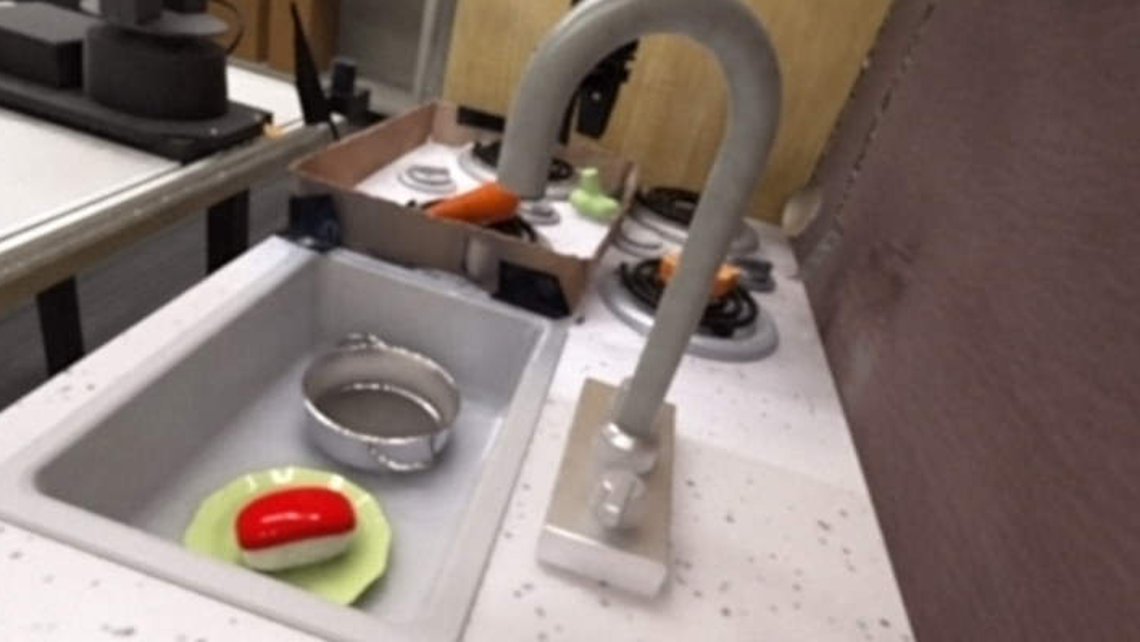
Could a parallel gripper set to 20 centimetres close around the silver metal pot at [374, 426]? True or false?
True.
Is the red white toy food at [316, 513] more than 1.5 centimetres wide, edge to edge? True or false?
True.
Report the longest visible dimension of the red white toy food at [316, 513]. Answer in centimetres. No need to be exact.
5
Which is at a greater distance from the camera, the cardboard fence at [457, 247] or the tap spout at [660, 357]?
cardboard fence
